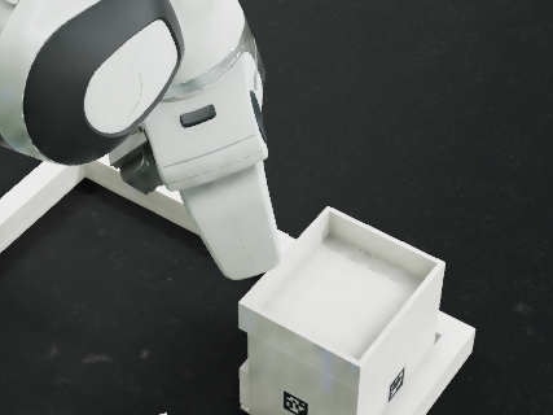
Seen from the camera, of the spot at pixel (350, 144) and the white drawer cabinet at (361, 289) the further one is the spot at pixel (350, 144).
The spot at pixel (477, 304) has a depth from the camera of 1103 millimeters.
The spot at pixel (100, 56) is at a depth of 724 millimeters.
